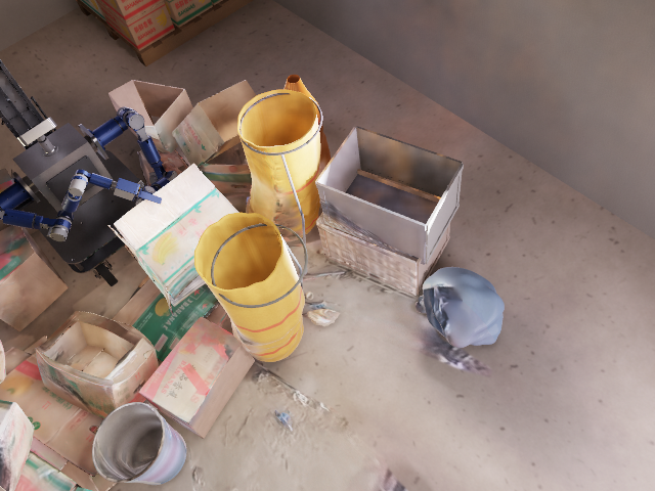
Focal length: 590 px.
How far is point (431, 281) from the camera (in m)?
2.680
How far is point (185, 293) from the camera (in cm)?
264.4
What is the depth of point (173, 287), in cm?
238.0
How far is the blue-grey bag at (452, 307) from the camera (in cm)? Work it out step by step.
True size: about 34.8 cm
Endpoints: (424, 307), (504, 307)
Apparent size = 504 - 424 = 80 px
Depth = focal length * true size / apparent size = 590 * 34.8 / 80 = 256.6 cm
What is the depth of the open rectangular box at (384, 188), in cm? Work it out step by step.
True size: about 61.6 cm
Endpoints: (326, 164), (453, 217)
Apparent size = sqrt((453 - 326)^2 + (217 - 164)^2) = 138 px
Depth = focal length * true size / apparent size = 590 * 61.6 / 138 = 263.4 cm
